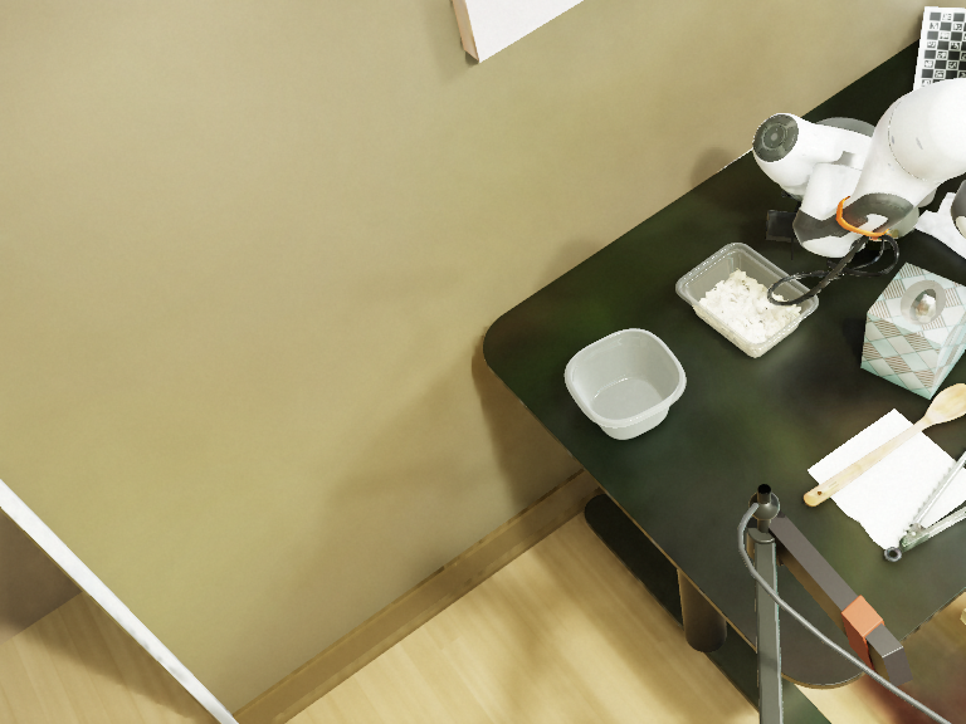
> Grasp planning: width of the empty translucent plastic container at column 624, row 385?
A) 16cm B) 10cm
A
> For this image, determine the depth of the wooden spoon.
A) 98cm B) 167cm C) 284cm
B
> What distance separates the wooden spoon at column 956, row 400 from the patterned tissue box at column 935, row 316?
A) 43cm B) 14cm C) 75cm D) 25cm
B
